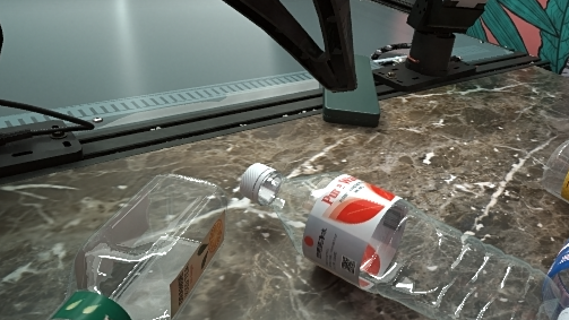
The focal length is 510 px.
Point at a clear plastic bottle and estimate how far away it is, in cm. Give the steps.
Location: (351, 227)
Opposite edges: (385, 297), (427, 214)
Apparent size = √((427 − 385)² + (297 − 214)²) = 93 px
True size ≈ 5.9 cm
Distance = focal length × true size ÷ apparent size = 510 × 5.9 ÷ 93 = 32.4 cm
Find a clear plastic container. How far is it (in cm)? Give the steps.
Location: (139, 278)
Opposite edges: (82, 243), (183, 308)
Apparent size = √((183 − 82)² + (308 − 243)²) = 120 px
True size ≈ 6.7 cm
Distance = focal length × true size ÷ apparent size = 510 × 6.7 ÷ 120 = 28.5 cm
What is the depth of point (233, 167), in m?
0.474
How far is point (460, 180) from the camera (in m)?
0.513
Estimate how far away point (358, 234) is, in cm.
32.1
